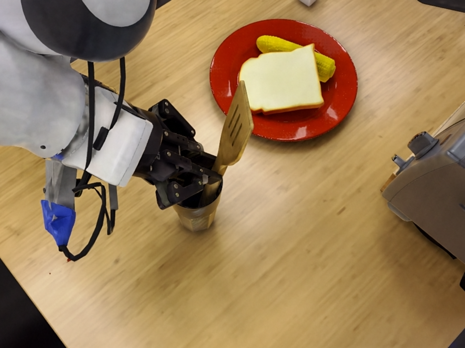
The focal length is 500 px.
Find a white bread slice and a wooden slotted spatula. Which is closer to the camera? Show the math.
White bread slice: pixel (283, 89), depth ~ 83.6 cm
Wooden slotted spatula: pixel (230, 153), depth ~ 56.6 cm
Comparison: 56.6 < 83.6
Closer: wooden slotted spatula
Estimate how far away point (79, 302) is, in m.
0.72
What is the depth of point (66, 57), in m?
0.45
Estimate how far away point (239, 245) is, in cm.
76.0
